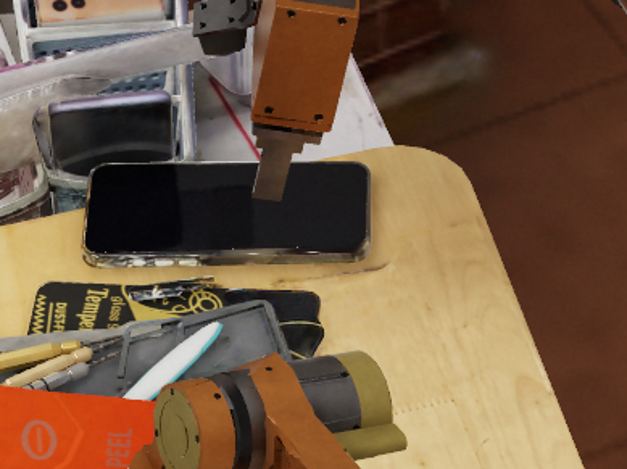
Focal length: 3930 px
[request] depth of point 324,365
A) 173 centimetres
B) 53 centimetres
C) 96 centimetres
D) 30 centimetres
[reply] A
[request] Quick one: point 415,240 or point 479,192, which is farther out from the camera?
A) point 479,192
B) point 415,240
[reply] A
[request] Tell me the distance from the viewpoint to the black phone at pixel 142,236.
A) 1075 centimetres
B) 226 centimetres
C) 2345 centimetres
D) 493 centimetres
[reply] B
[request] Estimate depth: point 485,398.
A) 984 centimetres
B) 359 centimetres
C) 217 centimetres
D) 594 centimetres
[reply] C
